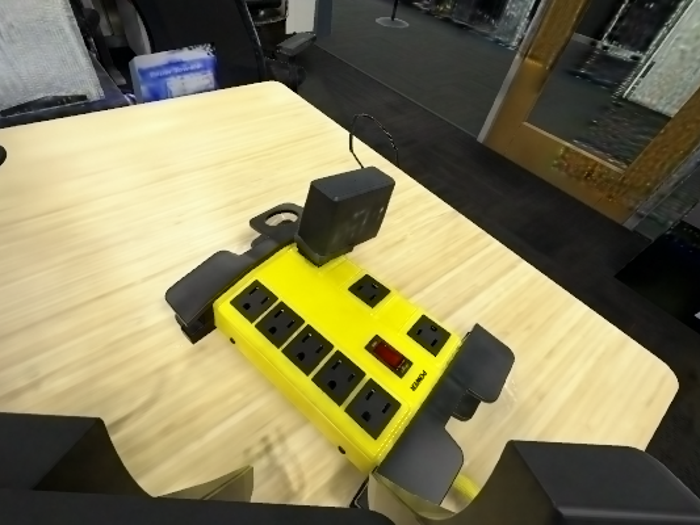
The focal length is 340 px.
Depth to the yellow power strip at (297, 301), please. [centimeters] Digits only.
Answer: 26.0
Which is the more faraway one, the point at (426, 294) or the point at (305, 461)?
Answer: point at (426, 294)
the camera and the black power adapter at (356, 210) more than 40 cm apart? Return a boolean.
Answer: false
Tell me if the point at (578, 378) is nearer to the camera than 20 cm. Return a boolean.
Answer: false
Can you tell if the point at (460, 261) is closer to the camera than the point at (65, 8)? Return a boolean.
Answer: true
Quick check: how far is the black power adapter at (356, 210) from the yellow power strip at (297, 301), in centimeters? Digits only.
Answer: 8.4
